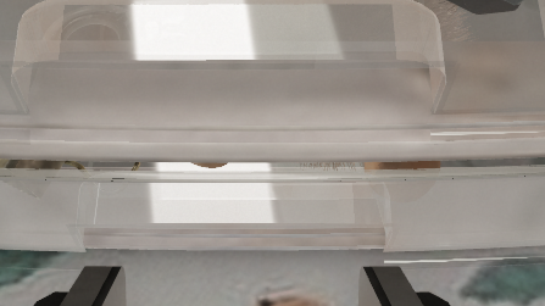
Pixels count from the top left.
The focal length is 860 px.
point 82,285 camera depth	14.3 centimeters
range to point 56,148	16.2 centimeters
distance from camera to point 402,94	16.4 centimeters
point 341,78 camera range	16.5 centimeters
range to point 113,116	16.1 centimeters
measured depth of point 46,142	16.0 centimeters
